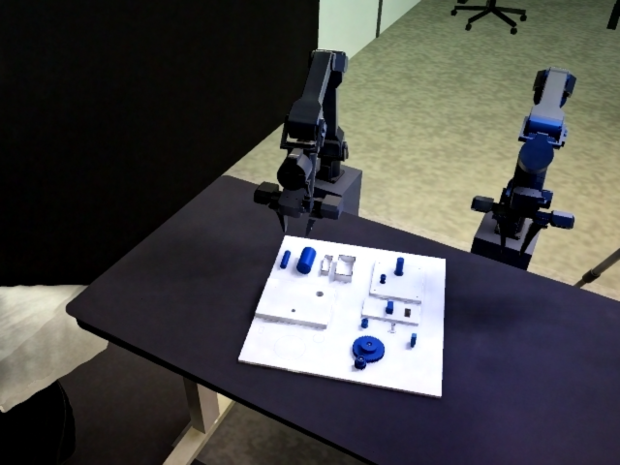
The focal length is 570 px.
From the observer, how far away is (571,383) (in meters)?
1.074

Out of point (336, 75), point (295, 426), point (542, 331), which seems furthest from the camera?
point (336, 75)

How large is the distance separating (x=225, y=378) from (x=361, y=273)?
15.53 inches

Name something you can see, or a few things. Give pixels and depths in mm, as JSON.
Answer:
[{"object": "large blue cylinder", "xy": [303, 260], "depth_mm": 1267}, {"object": "large blue gear", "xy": [371, 354], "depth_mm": 1097}, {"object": "white task board", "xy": [323, 309], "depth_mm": 1179}]

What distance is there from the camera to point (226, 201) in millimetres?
1496

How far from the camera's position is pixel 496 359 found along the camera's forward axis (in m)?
1.113

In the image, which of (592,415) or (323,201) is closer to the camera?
(592,415)

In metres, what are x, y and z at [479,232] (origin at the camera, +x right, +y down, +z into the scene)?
(0.421, -0.001, 1.425)

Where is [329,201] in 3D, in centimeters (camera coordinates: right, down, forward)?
(4.2, -6.6, 120.0)

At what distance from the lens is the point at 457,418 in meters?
1.010

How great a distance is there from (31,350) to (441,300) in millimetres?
955

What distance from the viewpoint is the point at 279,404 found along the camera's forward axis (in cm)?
102.5

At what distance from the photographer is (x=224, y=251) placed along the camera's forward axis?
1.344 m

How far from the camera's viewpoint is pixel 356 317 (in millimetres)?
1183

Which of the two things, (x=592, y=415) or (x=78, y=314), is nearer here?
(x=592, y=415)

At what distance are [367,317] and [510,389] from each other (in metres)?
0.302

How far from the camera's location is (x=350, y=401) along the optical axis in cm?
103.3

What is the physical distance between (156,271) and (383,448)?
2.070ft
